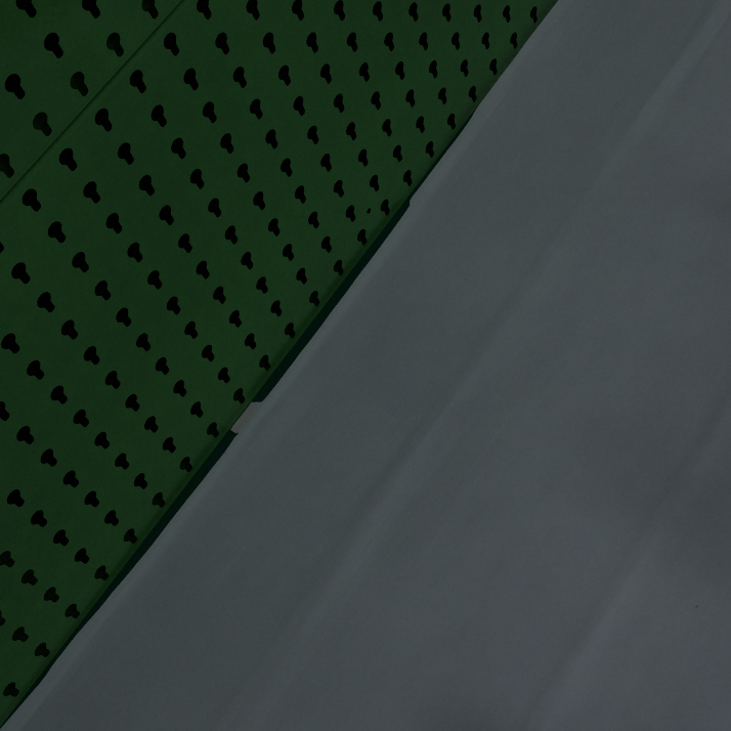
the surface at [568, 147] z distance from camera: 173cm
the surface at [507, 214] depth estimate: 170cm
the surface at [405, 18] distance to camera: 159cm
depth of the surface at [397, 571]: 150cm
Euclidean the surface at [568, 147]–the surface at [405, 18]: 28cm
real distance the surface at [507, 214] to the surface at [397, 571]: 47cm
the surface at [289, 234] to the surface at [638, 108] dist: 49cm
